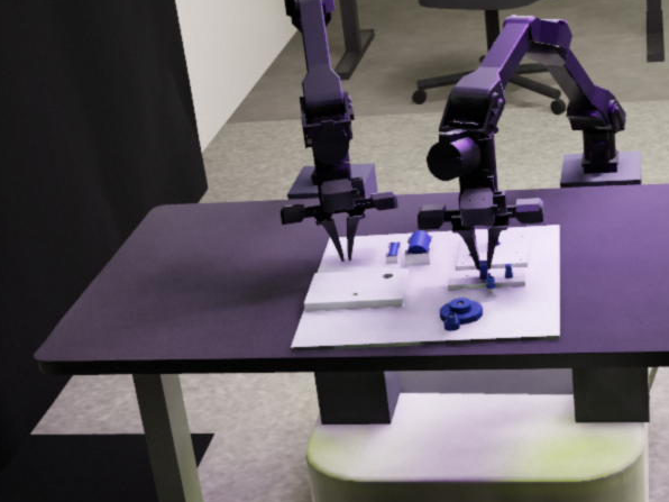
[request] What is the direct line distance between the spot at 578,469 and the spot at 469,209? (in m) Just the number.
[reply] 0.73
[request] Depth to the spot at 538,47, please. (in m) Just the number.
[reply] 2.23
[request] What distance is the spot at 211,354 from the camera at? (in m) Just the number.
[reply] 2.04
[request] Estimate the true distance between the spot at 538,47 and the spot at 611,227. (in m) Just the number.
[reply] 0.31
